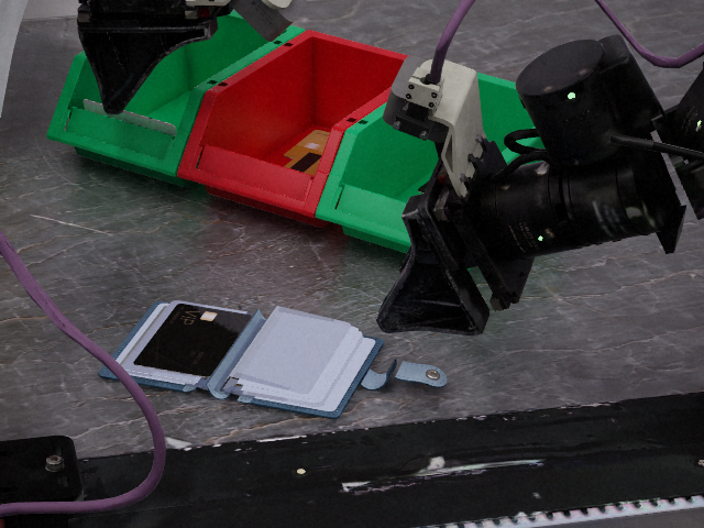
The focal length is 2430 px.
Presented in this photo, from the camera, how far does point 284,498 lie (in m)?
1.466

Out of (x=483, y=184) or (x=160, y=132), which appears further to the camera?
(x=160, y=132)

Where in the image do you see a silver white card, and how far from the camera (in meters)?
(125, 116), 1.825 meters

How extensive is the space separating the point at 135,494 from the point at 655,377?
39.9 centimetres

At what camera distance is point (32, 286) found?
4.425 ft

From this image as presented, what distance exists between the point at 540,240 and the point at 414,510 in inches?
7.10

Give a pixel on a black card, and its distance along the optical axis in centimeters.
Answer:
(187, 337), 162.0 centimeters

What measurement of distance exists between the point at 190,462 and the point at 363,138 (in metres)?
0.342

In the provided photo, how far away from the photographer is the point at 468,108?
147.4 centimetres

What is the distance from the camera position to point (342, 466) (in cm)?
150.0

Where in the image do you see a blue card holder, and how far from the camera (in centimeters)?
(319, 371), 157.7 centimeters

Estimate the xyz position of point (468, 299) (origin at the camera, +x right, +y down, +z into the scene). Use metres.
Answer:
(0.072, 0.022, 1.503)

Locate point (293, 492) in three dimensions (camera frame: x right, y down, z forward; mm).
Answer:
(-36, 138, 1472)

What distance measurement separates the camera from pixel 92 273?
1717 millimetres

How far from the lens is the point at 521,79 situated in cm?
143.7

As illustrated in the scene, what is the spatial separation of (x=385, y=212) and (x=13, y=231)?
0.903 feet

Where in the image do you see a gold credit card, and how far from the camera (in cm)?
(309, 145), 189.2 cm

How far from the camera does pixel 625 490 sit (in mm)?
1479

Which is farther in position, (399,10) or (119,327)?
(399,10)

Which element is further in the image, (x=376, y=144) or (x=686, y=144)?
(x=376, y=144)

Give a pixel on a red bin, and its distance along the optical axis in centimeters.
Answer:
(315,79), 190.8 centimeters

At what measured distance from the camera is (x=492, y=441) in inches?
60.13
